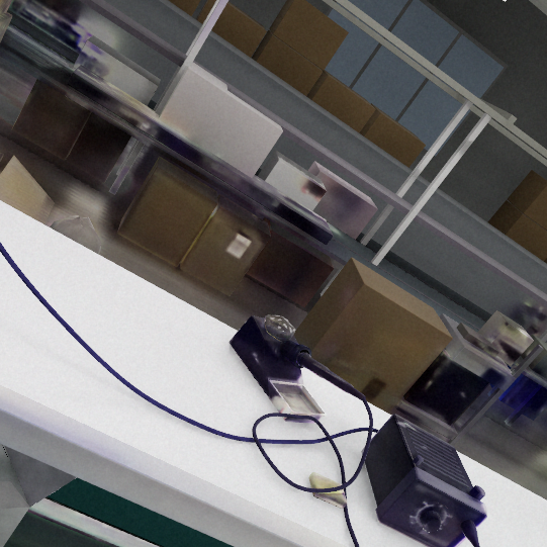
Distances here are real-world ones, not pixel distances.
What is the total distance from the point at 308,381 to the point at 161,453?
387 mm

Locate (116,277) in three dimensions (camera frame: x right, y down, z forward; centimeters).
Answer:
(-21.0, 0.7, 95.4)

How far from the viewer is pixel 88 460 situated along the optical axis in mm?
665

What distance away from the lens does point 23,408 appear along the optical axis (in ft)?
2.116

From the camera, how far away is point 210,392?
84.8 centimetres

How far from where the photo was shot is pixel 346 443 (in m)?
0.952

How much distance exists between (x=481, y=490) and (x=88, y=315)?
1.688 ft

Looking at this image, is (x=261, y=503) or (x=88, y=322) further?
(x=88, y=322)

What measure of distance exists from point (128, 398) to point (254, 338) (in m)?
0.258

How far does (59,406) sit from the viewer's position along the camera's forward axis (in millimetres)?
663

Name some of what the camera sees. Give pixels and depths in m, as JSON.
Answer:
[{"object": "looped black cord", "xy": [267, 458], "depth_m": 0.780}, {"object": "black soldering station", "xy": [433, 497], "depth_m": 0.816}, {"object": "black soldering iron stand", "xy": [264, 360], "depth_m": 0.940}]

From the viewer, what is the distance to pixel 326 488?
785mm

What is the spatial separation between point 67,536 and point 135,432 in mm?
562

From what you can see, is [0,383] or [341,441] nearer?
[0,383]

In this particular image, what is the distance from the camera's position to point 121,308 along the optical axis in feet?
2.919

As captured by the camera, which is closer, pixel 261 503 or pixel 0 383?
pixel 0 383

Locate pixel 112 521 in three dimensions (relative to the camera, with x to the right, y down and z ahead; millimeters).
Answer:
(-285, 439, 1227)

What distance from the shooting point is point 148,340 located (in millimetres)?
864
